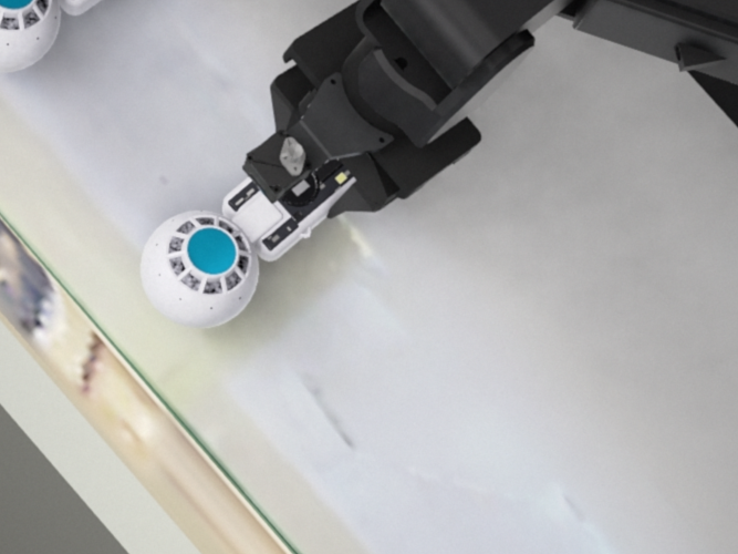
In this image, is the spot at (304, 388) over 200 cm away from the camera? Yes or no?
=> no
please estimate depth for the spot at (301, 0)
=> approximately 121.1 cm
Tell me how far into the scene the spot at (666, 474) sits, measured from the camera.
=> approximately 118.6 cm
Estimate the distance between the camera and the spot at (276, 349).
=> approximately 118.8 cm
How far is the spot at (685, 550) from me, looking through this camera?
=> approximately 118.2 cm
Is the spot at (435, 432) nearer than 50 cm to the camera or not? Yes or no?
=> no
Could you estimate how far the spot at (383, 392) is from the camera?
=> approximately 118.7 cm
